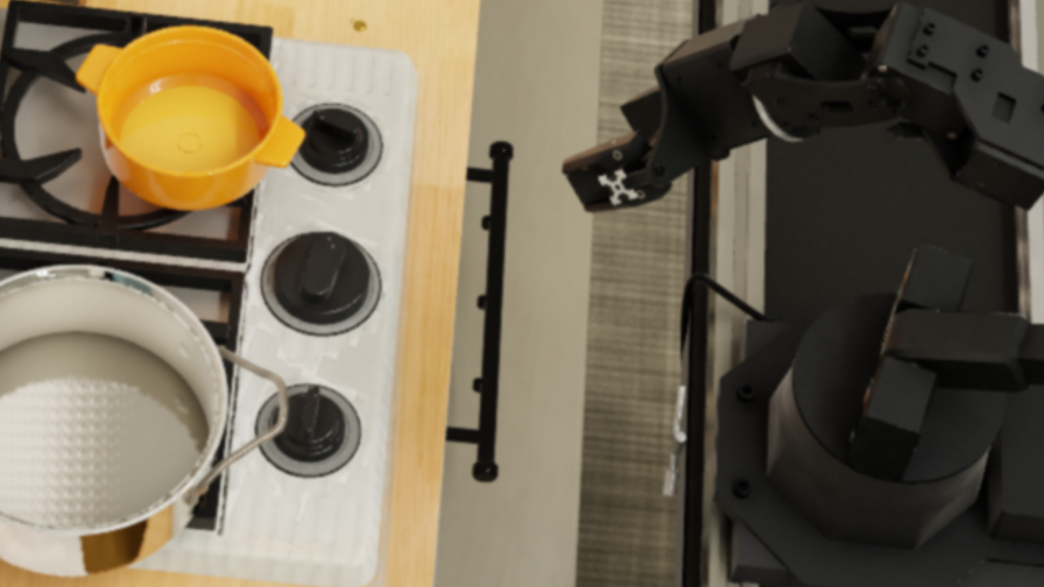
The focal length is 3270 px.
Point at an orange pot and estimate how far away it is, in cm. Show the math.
Pixel: (170, 134)
Opposite edges: (102, 146), (279, 81)
Apparent size = sqrt((279 - 102)^2 + (146 - 81)^2) = 189 px
Actual size ≈ 9.4 cm
Depth = focal length * actual size / apparent size = 3270 * 9.4 / 189 = 162.6 cm
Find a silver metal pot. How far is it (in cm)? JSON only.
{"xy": [74, 362], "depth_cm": 157.0}
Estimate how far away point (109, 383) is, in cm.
156.6
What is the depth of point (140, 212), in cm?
164.8
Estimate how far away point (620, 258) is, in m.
2.542
